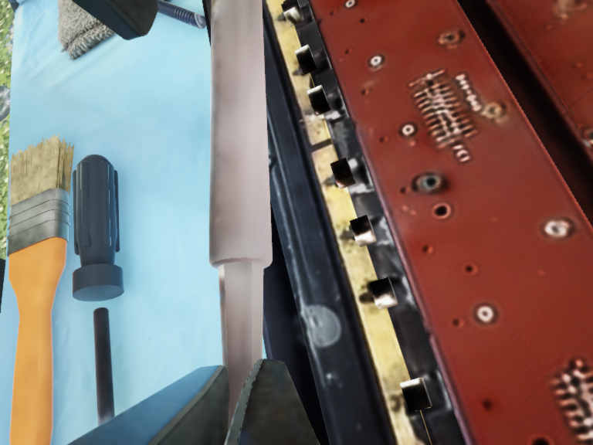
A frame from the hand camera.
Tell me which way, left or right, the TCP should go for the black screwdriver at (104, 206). left
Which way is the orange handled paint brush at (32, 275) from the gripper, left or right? left
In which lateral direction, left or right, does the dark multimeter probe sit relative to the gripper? left
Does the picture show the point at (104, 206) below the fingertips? no
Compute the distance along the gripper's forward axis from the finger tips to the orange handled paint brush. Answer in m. 0.126 meters
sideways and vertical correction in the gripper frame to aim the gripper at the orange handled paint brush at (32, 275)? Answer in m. left by 0.120 meters; down by 0.030 meters
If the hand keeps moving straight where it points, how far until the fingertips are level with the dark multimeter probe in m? 0.195 meters
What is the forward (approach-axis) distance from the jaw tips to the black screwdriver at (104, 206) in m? 0.128 meters
